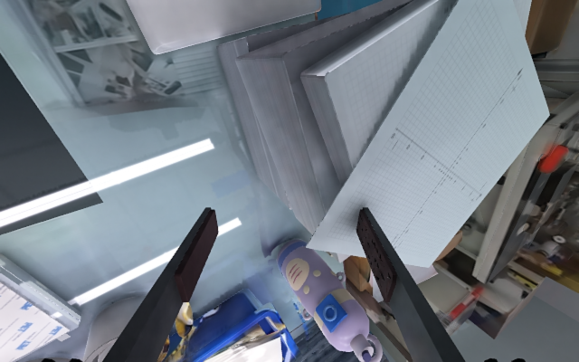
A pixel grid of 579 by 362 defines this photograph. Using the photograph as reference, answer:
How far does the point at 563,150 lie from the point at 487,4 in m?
1.875

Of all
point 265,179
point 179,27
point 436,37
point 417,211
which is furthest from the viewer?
point 265,179

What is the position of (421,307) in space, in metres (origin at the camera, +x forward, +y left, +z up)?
(0.089, -0.051, -0.049)

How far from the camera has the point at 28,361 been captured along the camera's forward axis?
28.8cm

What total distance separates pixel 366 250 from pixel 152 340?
0.368 ft

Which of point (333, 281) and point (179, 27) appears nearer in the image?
point (179, 27)

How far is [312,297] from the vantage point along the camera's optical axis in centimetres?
33.6

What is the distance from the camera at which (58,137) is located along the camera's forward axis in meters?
0.220

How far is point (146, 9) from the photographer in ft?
0.696

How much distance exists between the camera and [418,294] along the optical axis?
94mm

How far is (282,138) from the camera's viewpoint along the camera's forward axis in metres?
0.173

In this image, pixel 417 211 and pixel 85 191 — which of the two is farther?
pixel 85 191

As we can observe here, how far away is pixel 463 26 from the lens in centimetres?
12.2

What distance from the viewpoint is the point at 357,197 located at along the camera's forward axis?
0.147 meters

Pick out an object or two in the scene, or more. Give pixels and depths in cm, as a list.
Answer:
- purple water bottle [313,278]: 35.1 cm

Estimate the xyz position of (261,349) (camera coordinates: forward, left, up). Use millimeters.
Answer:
(373, 46, -274)

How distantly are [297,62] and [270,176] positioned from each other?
6.96 inches

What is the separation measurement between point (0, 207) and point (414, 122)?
14.45 inches
